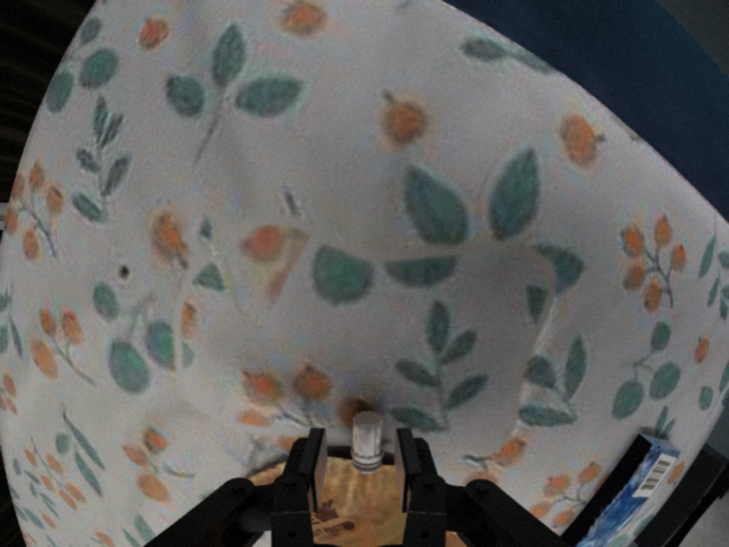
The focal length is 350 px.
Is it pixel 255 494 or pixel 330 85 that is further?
pixel 330 85

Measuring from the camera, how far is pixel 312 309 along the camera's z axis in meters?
0.17

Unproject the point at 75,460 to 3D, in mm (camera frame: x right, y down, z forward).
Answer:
(-235, 152, 187)

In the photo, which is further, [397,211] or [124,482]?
[124,482]

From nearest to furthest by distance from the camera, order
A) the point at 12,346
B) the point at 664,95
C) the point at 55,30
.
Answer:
the point at 664,95
the point at 12,346
the point at 55,30

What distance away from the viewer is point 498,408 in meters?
0.18

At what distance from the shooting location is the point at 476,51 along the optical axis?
151mm

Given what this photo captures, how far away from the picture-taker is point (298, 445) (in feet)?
0.46

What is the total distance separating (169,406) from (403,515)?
15.1 cm

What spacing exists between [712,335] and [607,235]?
14.9cm

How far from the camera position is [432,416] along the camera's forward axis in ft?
0.58

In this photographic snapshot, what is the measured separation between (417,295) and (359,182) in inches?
2.39

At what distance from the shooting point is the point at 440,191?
16.1 cm

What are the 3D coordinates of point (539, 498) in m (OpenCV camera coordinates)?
(0.121, 0.155, 0.186)

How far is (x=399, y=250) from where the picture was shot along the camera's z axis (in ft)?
0.54

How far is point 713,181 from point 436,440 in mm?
268

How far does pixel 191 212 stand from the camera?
16.3cm
